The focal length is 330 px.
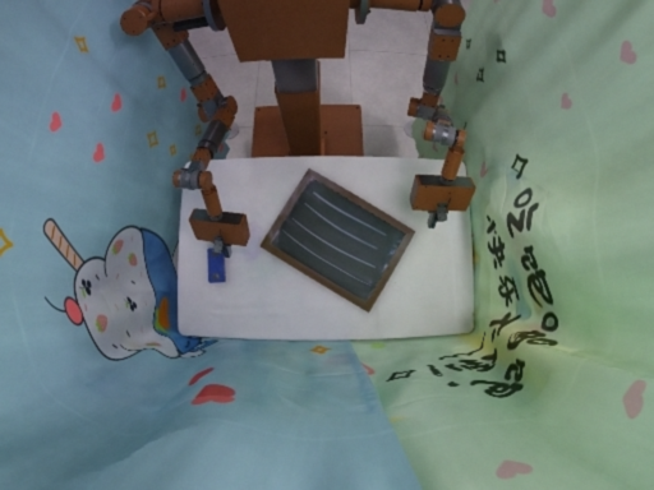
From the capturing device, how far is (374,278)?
1.01m

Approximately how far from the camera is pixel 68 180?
0.52 meters

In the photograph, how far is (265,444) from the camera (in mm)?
328

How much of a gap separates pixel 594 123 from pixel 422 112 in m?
0.57

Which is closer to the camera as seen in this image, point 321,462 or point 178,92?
point 321,462

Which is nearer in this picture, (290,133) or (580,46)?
(580,46)

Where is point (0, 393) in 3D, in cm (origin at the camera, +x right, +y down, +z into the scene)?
(-47.6, 21.7, 26.4)

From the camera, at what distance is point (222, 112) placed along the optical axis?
2.742 ft

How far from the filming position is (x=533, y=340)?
1.799ft

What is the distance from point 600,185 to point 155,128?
1123mm

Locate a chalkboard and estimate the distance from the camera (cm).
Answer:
[331,246], 101.6 cm

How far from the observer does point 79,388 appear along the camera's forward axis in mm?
426

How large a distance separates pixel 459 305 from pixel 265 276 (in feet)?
2.11

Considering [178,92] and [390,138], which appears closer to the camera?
[178,92]

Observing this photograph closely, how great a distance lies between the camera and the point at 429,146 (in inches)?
57.13

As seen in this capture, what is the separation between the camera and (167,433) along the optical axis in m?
0.32

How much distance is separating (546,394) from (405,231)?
684 mm

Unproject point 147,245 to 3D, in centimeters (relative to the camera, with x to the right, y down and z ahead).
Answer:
(-56.4, 0.2, 91.6)
